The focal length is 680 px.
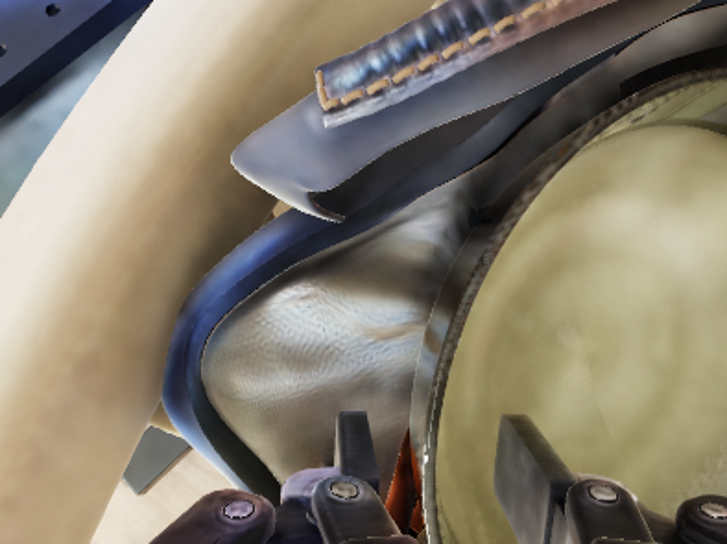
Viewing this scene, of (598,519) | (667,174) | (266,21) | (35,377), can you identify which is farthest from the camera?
(667,174)

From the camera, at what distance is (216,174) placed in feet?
0.55

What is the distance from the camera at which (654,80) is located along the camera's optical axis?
0.639ft

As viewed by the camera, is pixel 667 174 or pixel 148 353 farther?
pixel 667 174

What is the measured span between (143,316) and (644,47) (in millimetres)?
145

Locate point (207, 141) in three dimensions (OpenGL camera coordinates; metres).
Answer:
(-0.036, 0.030, -0.158)

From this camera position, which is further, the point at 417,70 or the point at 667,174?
the point at 667,174

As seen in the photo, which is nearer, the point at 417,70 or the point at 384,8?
the point at 417,70

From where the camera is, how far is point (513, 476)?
0.15m

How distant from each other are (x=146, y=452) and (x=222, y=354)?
786 millimetres

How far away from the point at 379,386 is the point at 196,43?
0.395 feet

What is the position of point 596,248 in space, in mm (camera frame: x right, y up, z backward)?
(85, 8, -250)

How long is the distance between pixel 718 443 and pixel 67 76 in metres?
0.30

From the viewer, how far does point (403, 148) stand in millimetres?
173

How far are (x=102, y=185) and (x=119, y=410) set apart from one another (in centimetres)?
5.7

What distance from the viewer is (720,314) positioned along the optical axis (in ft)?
0.89

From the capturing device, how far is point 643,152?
0.23m

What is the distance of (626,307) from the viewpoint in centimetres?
26.4

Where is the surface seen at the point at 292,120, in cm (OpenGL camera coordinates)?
(-1.4, 3.0, -13.8)

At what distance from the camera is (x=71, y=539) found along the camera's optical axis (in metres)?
0.16

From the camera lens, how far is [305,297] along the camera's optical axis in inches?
7.14

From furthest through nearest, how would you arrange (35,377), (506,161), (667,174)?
(667,174)
(506,161)
(35,377)
